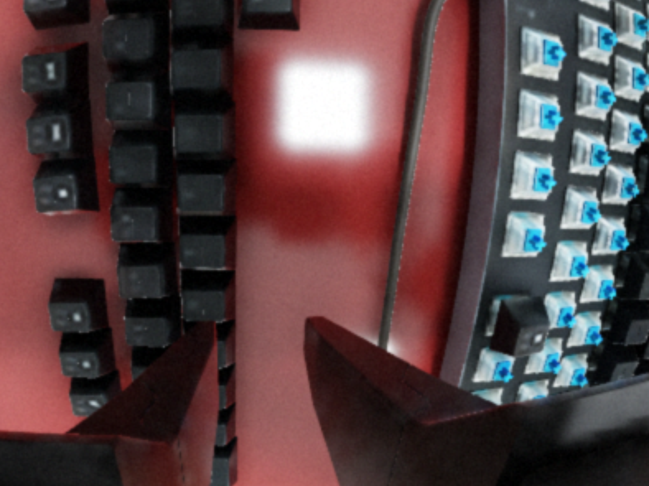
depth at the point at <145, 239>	0.13 m
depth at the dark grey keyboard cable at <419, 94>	0.13 m
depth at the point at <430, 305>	0.17 m
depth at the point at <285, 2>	0.12 m
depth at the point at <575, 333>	0.16 m
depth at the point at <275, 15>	0.12 m
